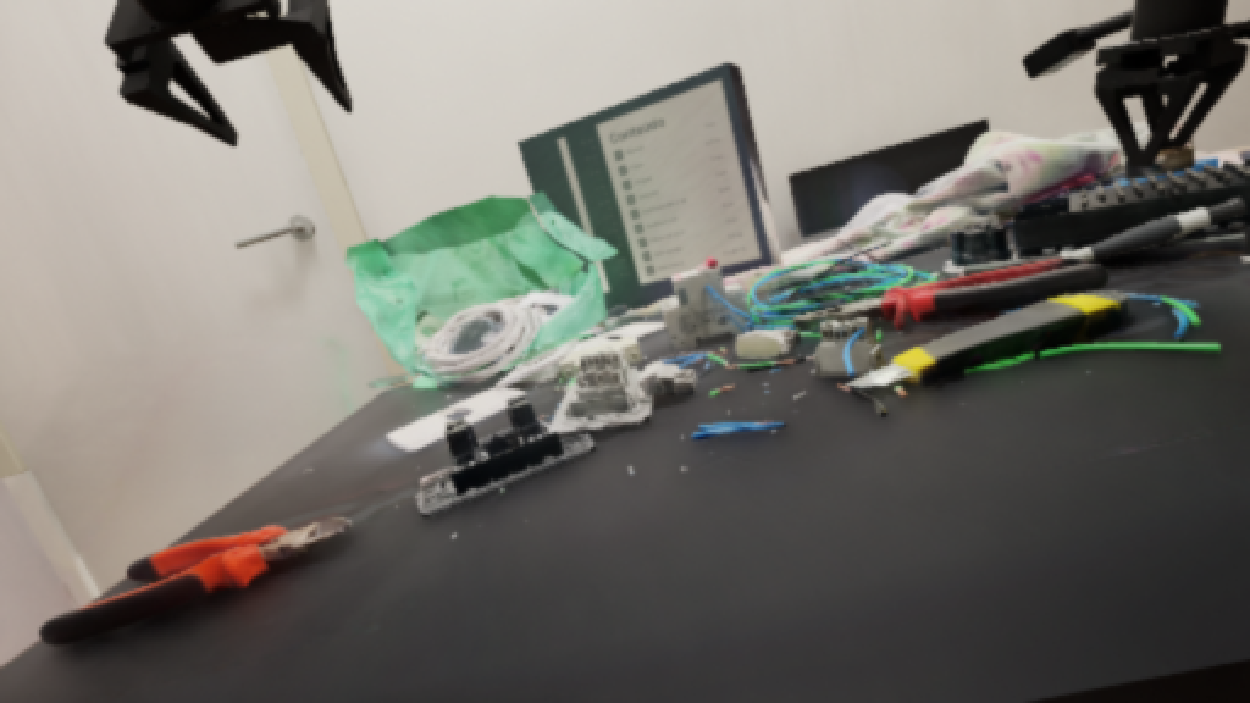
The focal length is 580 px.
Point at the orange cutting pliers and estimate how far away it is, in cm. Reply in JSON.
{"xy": [186, 560], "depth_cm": 35.8}
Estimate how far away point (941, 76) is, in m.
1.054
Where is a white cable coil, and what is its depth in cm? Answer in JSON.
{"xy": [447, 338], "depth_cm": 74.7}
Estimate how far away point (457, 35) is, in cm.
106.2
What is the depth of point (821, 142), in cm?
108.8
